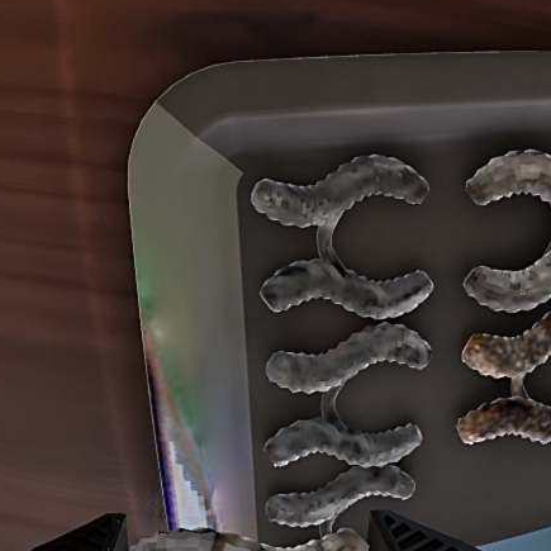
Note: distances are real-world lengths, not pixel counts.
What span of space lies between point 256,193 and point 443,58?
2.40 inches

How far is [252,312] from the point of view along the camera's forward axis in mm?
169

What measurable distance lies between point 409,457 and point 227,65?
137mm

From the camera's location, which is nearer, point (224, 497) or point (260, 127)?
point (260, 127)

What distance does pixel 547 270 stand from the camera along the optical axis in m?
0.161

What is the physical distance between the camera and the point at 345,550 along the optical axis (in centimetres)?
12.5

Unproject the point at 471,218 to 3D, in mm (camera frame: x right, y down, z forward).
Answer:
(58, -15, 167)

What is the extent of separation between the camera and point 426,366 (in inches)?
7.06

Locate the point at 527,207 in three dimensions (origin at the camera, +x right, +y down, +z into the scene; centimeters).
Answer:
(7.8, -1.8, 16.8)

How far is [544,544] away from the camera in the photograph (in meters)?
0.205

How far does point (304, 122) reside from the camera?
144mm

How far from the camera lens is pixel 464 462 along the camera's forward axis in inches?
7.54

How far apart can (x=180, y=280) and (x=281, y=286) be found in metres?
0.028

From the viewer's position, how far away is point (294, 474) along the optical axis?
186mm

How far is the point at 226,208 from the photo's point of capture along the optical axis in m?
0.160

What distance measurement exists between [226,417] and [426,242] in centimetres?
7.8

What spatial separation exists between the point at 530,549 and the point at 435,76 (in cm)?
18.4

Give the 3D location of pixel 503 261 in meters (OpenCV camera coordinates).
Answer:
(0.070, -0.002, 0.172)

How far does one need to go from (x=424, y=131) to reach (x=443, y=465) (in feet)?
0.369
